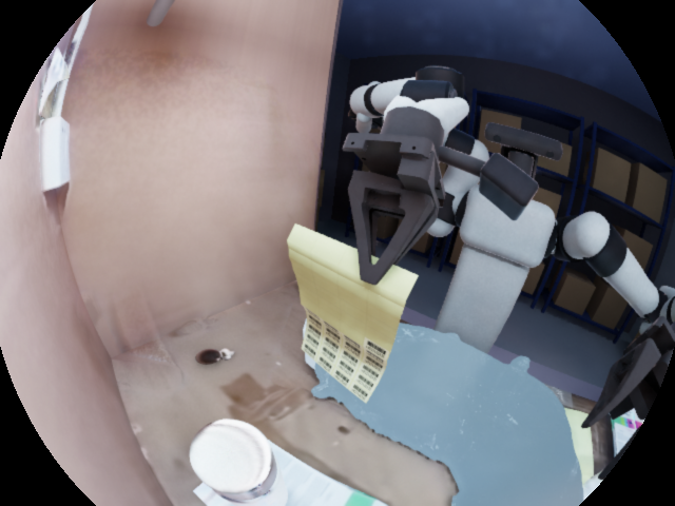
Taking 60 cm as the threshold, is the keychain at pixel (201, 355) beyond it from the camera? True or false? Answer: False.
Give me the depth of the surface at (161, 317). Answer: 39.0 cm.
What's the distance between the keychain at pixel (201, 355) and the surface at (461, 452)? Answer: 46.8 cm.
